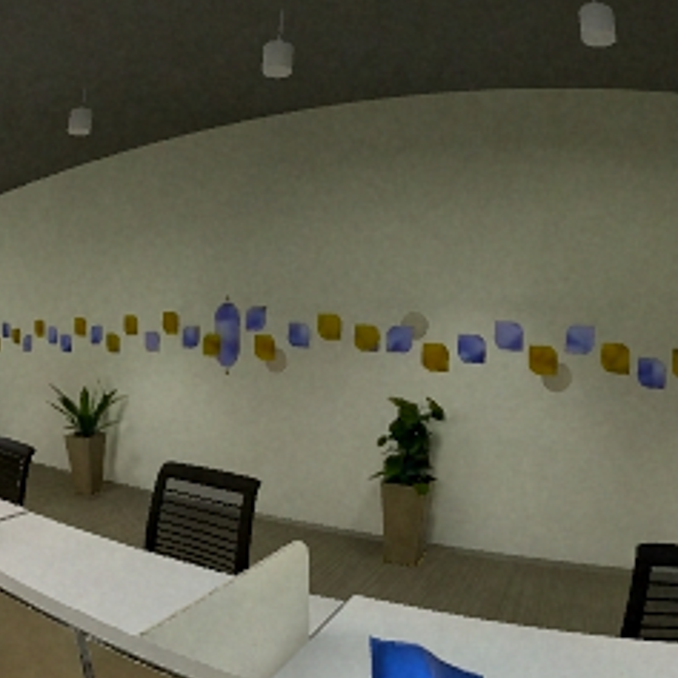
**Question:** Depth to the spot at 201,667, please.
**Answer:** Approximately 489 millimeters

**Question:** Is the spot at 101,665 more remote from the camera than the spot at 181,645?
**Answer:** No

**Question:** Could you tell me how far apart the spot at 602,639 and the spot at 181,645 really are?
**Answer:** Approximately 927 millimeters

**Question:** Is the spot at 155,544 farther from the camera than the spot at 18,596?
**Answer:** Yes

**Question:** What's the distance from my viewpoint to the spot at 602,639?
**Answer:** Approximately 1024 millimeters

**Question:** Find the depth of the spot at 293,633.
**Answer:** Approximately 1027 millimeters

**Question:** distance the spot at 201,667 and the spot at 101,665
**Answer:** Approximately 151 millimeters

